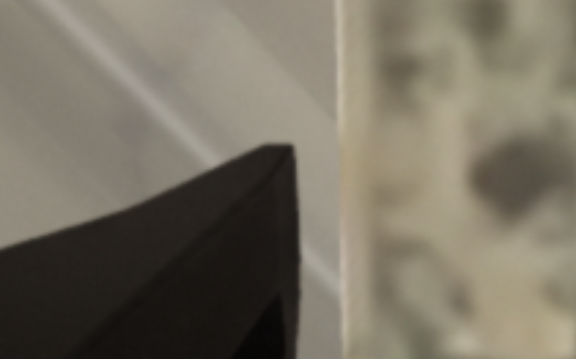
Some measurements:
[request] depth from camera for the spot at pixel 528,110
I need it in m.
[reply] 0.133
[request] depth of the spot at pixel 83,286
I need it in m.
[reply] 0.078
[request] What distance separates the spot at pixel 17,349 from the spot at pixel 410,105 in m?
[reply] 0.071
[request] Estimate the camera's range to the spot at pixel 410,105. I need it in m.
[reply] 0.133
[request] What's the distance from my viewpoint to the spot at pixel 346,163 in m?
[reply] 0.137
[request] Estimate the camera's range to the spot at pixel 522,20. I need it in m.
[reply] 0.128
[request] How far into the scene is the spot at pixel 17,349, counting from the camera in m?
[reply] 0.067
